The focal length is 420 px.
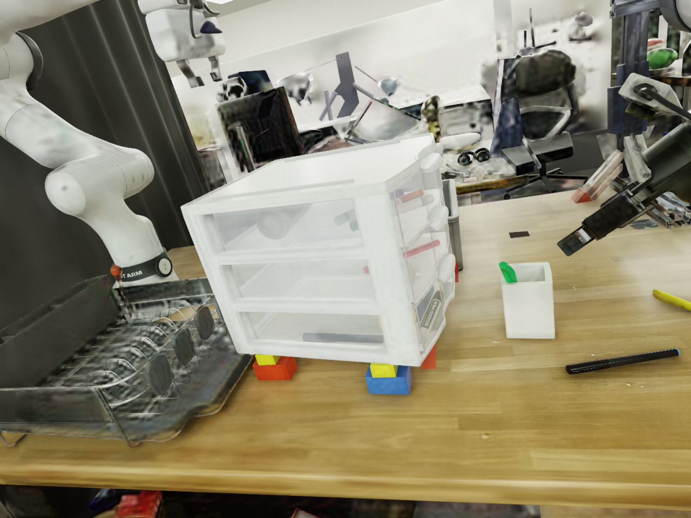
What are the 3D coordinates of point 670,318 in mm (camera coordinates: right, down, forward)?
(471, 86, 609)

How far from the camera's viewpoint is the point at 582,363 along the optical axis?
55.0cm

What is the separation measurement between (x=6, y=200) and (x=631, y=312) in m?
1.360

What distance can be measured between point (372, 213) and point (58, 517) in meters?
1.056

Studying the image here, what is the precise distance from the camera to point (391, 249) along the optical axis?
495mm

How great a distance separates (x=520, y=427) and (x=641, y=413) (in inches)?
5.25

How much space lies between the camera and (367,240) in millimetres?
502

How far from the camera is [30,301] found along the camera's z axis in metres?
1.075

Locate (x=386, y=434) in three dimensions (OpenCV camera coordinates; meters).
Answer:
(0.052, 0.223, 0.535)

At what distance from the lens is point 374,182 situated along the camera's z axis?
19.03 inches

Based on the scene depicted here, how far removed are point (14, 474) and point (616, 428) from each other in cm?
83.5

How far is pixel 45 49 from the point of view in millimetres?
1193

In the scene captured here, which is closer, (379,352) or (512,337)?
(379,352)

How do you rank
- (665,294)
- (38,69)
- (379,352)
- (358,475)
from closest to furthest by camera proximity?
(358,475) < (379,352) < (665,294) < (38,69)

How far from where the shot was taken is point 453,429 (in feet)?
1.702

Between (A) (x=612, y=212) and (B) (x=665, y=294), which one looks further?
(B) (x=665, y=294)

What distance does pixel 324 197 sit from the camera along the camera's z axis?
499 mm
